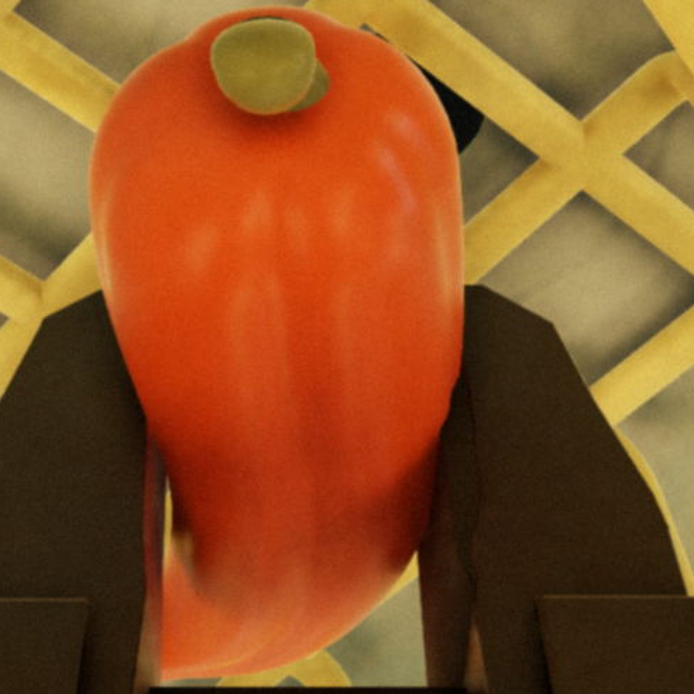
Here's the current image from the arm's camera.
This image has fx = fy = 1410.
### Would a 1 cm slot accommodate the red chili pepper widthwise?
no

